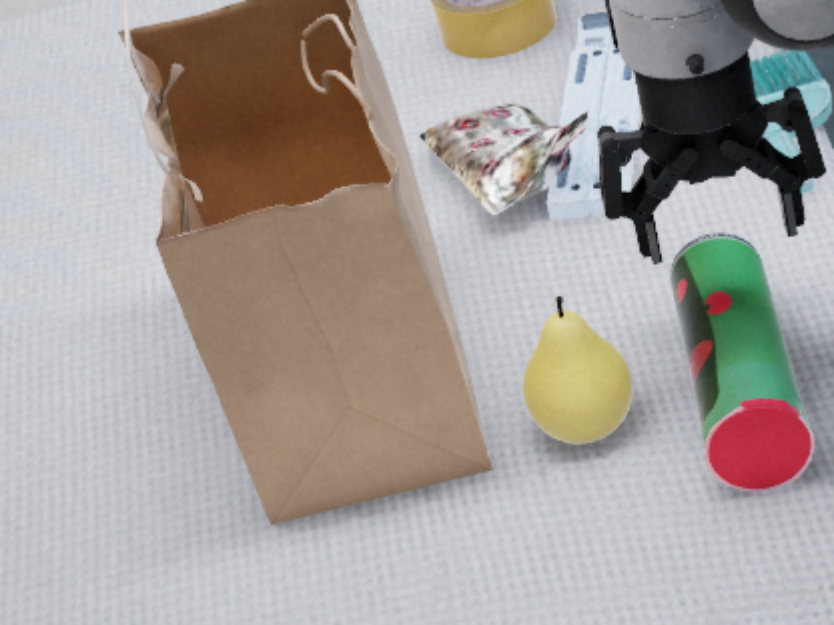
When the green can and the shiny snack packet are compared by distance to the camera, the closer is the green can.
